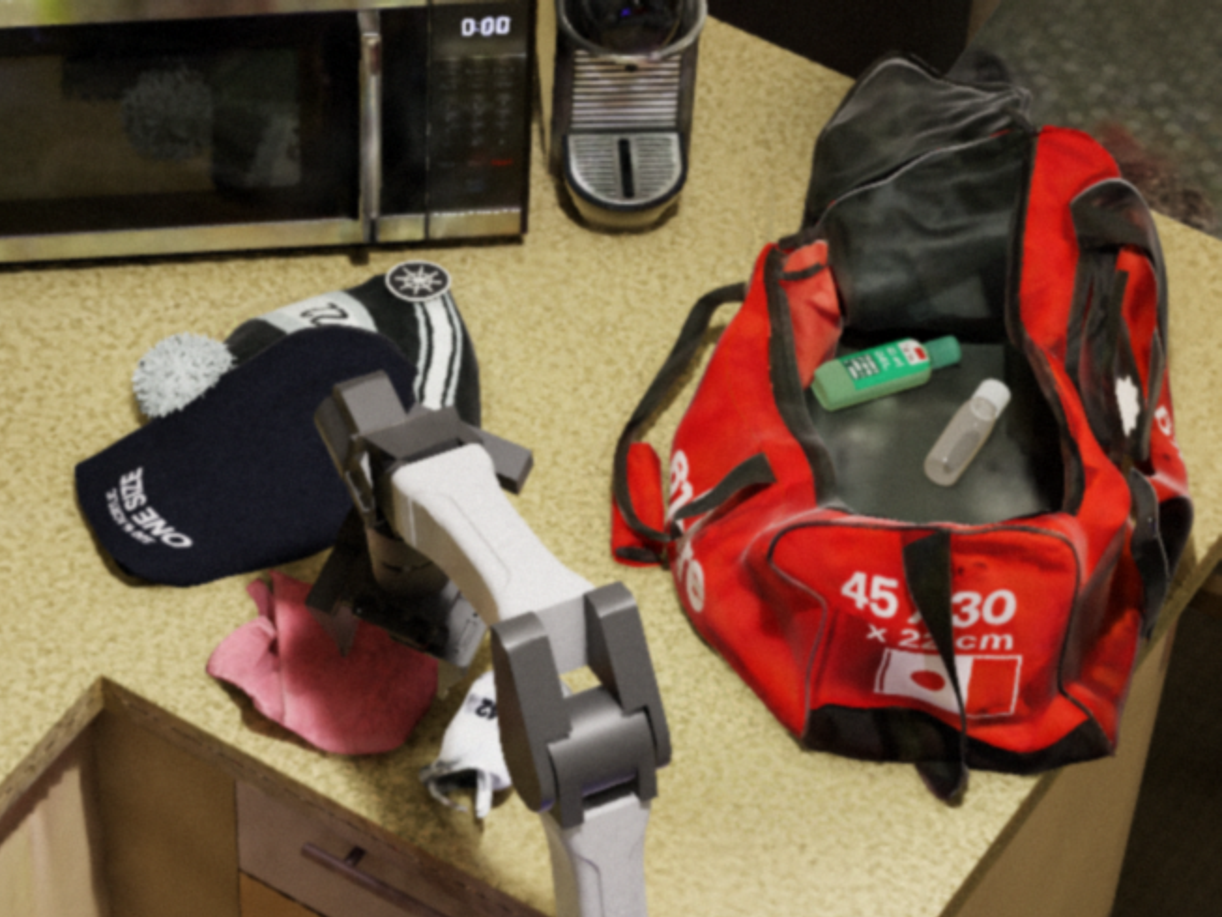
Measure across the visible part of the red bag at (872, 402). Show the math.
Physical size ≈ 42.0 cm
Edge pixels: (681, 329), (1192, 524)
Size in the image = √((1192 − 681)² + (524 − 329)²) = 547 px
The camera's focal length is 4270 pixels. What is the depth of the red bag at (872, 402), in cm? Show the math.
Distance = focal length × physical size ÷ size in the image = 4270 × 42.0 ÷ 547 = 327.9 cm
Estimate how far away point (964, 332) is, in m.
3.266
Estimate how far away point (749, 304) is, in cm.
320.0
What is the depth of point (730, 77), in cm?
346.7
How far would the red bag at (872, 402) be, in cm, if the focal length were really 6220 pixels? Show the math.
Distance = focal length × physical size ÷ size in the image = 6220 × 42.0 ÷ 547 = 477.6 cm
